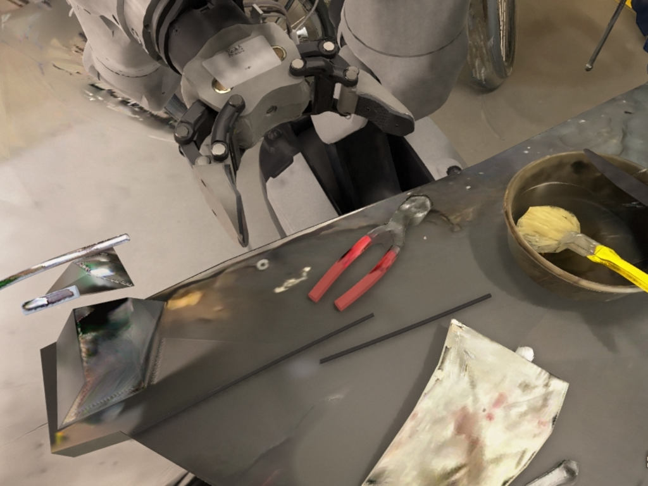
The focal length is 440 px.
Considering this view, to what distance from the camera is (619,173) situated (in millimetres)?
442

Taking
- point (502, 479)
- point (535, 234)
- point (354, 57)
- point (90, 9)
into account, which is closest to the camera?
point (90, 9)

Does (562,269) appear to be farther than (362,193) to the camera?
No

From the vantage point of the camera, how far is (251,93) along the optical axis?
260mm

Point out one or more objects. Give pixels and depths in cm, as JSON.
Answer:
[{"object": "red handled cutter", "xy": [399, 219], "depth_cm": 54.3}, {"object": "yellow paintbrush", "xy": [538, 234], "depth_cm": 49.4}, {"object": "thin dark rod", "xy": [443, 313], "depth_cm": 48.3}, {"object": "stained cream rag", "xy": [479, 445], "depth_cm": 38.9}, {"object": "dark angular block", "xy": [101, 347], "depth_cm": 44.9}]

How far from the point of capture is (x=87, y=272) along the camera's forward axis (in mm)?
455

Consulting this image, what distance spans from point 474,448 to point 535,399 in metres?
0.074

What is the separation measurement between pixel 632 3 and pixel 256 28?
673mm

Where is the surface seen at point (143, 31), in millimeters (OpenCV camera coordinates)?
(-112, -131, 274)

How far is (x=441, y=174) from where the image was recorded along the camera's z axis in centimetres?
130.0

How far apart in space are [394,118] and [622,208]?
397mm

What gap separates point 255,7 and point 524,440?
409 mm

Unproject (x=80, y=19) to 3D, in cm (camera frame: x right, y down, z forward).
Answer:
(-22.3, -20.4, 40.4)

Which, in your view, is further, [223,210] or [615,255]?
[615,255]

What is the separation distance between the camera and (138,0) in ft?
0.871

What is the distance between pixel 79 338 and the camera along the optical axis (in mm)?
454

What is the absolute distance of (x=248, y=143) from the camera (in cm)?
27.9

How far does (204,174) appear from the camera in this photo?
0.228m
